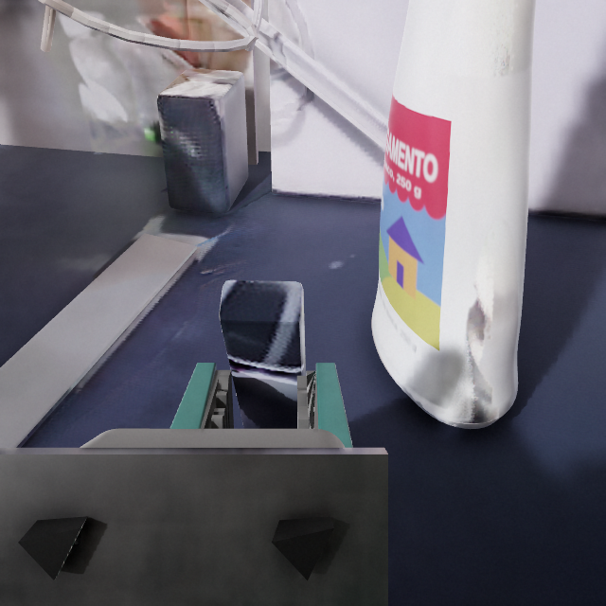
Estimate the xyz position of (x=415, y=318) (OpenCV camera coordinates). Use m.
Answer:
(0.037, 0.005, 0.222)

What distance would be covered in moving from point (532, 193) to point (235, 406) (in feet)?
0.682

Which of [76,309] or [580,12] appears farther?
[580,12]

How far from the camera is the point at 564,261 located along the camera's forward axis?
32.3 cm

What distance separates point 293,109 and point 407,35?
0.537ft

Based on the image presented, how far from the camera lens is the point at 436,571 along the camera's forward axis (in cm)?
18.7

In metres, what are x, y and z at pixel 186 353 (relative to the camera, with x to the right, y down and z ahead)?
(-0.046, 0.020, 0.264)

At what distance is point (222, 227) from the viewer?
348 millimetres

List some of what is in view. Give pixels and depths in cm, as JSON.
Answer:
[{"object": "grey ruler", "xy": [66, 337], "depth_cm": 26.7}, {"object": "rectangular block", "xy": [198, 183], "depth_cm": 34.9}, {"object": "white glue bottle", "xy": [477, 297], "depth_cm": 20.3}]

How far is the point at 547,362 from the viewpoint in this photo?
10.29 inches

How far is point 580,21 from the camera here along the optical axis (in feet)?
1.001

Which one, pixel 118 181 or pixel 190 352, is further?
pixel 118 181

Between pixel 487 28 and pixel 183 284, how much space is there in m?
0.175

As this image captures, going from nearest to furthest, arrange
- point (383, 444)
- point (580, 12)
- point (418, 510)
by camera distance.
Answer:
point (418, 510)
point (383, 444)
point (580, 12)

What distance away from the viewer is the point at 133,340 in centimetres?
27.1

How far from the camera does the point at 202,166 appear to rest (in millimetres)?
343

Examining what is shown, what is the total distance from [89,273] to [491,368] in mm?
190

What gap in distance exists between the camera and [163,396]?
0.800ft
